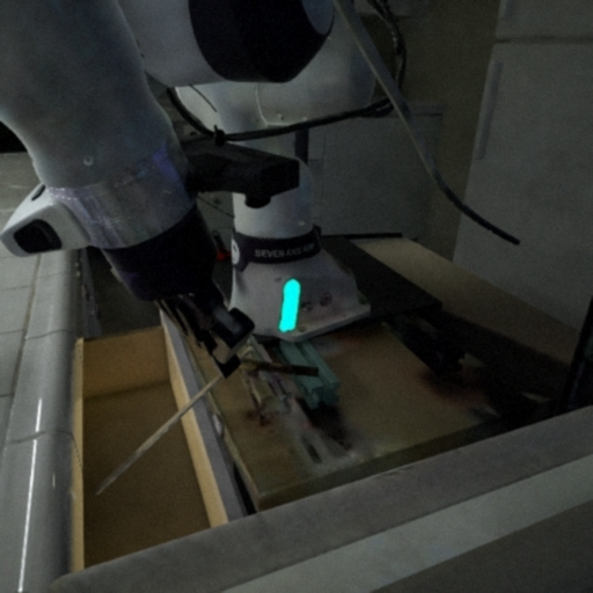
Relative to the camera, pixel (57, 414) sits at a depth of 15 inches.
Measured from the camera, the wooden chopstick at (112, 474) is 16 inches away.
Pixel (418, 577) and the wooden chopstick at (112, 474) are 10 inches apart.
The range from the camera to pixel (540, 17) is 53 inches.
The picture puts pixel (7, 537) at a depth of 11 inches.
